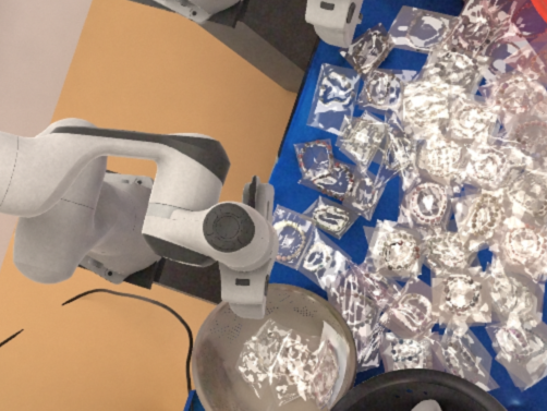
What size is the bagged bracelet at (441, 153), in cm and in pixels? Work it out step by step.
Actual size: about 7.4 cm
Endpoints: (421, 146), (463, 162)
Size in the image = sqrt((463 - 421)^2 + (162 - 146)^2) = 45 px
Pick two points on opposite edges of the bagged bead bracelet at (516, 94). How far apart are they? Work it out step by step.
Actual size: about 6.3 cm
Endpoints: (516, 113), (518, 75)
Size in the image = sqrt((518 - 516)^2 + (113 - 75)^2) = 38 px
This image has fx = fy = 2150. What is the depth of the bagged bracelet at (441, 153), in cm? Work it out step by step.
Distance = focal length * actual size / size in the image = 2150 * 7.4 / 45 = 353.6 cm
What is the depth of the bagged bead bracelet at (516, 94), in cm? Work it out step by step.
Distance = focal length * actual size / size in the image = 2150 * 6.3 / 38 = 356.4 cm
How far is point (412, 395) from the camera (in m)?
3.384
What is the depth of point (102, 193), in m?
3.387
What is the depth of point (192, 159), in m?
3.030
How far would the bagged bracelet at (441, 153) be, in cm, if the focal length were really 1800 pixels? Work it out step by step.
Distance = focal length * actual size / size in the image = 1800 * 7.4 / 45 = 296.0 cm
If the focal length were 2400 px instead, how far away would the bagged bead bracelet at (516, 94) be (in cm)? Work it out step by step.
Distance = focal length * actual size / size in the image = 2400 * 6.3 / 38 = 397.9 cm
